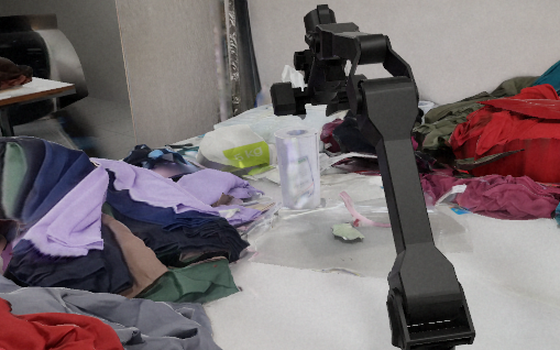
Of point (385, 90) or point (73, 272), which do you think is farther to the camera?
point (73, 272)

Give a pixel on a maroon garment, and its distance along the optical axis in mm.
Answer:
(505, 197), 1249 mm

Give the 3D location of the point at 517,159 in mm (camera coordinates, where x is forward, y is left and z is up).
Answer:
(1285, -483, 32)

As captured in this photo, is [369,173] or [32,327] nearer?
[32,327]

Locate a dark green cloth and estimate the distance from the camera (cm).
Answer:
(216,280), 101.2 cm

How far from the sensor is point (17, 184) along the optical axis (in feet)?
3.52

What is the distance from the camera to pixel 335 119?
1767 mm

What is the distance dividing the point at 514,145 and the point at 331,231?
16.34 inches

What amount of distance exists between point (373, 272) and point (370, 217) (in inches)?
8.71

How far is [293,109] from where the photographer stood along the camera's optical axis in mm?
1173

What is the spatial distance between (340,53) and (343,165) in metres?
0.61

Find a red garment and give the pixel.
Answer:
(551, 107)

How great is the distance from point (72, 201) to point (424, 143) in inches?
33.67

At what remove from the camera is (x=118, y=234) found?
103.7 centimetres

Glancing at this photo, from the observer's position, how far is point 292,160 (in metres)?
1.29

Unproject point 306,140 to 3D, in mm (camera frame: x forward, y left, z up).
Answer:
(1279, -54, 70)

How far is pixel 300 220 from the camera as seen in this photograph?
126.9 centimetres

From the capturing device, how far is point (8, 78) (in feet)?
8.87

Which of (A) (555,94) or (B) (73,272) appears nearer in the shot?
(B) (73,272)

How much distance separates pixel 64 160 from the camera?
110.5 cm
